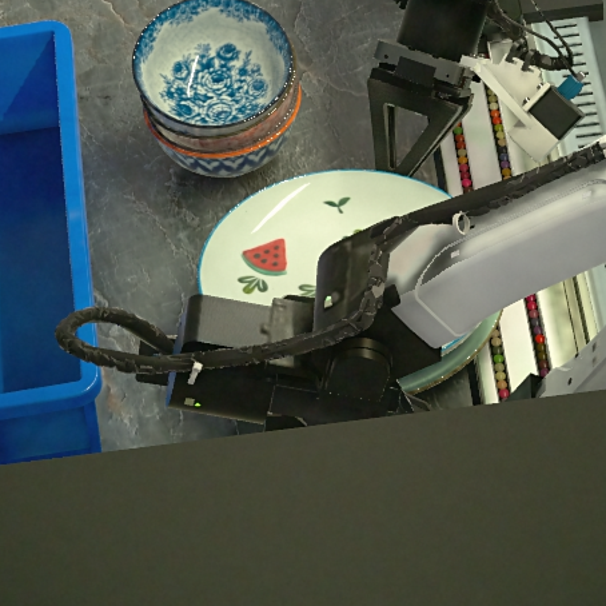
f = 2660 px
Q: Could you estimate how far the blue floral bowl @ (218, 90) is from the camera in feet?
A: 6.5 feet
Q: Check whether the width of the blue floral bowl @ (218, 90) is under 0.7 feet.
A: yes
Q: Guess how far the orange rimmed bowl @ (198, 163) is from the lens. (Unit: feet)
A: 6.4 feet
